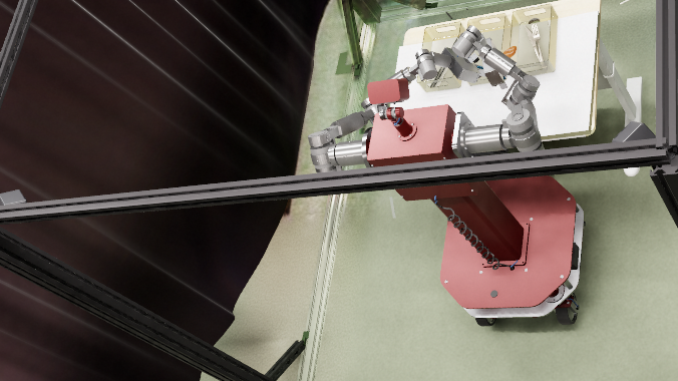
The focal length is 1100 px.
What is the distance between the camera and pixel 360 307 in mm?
4706

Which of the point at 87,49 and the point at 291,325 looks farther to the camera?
the point at 291,325

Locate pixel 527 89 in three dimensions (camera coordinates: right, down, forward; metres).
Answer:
(0.611, -0.327, 3.566)

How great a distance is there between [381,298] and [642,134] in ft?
8.361

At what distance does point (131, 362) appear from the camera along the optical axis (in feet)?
14.981

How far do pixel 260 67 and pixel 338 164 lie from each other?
153.1 cm

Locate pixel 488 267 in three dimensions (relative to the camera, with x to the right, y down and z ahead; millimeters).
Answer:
(558, 285, 4089)

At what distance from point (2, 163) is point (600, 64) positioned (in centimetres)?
222.2

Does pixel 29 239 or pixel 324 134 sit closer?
pixel 324 134

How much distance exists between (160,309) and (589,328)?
5.898 feet

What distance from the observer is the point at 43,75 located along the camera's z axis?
156.38 inches

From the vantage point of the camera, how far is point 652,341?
3.979 m

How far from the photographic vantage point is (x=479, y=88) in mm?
4091

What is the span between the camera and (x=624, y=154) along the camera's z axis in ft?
6.891

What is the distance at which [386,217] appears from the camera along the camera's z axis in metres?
4.856

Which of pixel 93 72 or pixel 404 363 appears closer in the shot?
pixel 93 72

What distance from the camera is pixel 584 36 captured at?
3.965 meters
